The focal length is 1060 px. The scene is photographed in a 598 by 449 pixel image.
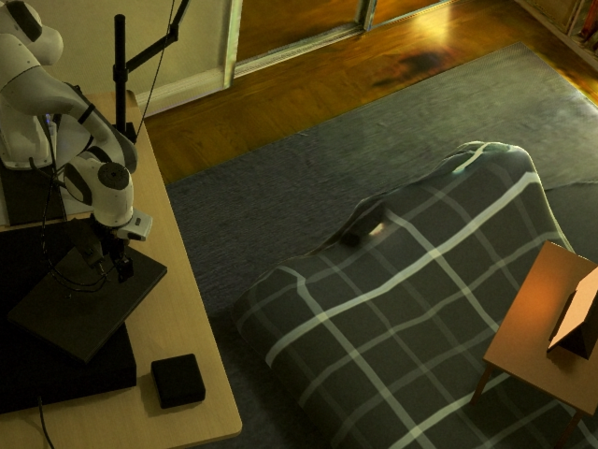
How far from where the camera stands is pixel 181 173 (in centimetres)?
424.3

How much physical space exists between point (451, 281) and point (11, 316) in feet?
5.111

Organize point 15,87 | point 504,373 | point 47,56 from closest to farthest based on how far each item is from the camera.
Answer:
1. point 15,87
2. point 47,56
3. point 504,373

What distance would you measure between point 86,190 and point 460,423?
1.442 metres

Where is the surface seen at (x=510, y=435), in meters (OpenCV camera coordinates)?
(0.634, 0.631, 3.172)

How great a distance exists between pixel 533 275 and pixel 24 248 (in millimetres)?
1536

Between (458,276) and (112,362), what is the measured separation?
143.1cm

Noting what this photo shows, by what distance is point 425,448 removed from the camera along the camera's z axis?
314.2 centimetres

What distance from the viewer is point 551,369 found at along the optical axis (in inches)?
119.49

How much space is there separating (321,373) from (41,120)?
118.0 centimetres

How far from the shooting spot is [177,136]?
4376mm

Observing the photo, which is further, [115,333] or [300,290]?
[300,290]

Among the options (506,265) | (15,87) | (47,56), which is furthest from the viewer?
(506,265)

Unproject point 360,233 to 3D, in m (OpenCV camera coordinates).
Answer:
(0.211, 0.031, 3.643)

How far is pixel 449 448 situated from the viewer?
3.136 m

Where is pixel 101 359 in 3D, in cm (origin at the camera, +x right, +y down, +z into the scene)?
(-46.4, 31.7, 247.8)

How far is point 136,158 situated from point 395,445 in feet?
4.201

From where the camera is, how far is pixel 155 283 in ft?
8.620

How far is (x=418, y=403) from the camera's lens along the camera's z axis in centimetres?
321.7

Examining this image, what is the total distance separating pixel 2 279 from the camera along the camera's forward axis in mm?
2595

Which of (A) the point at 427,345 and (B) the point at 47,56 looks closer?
(B) the point at 47,56

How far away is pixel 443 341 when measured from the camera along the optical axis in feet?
11.037
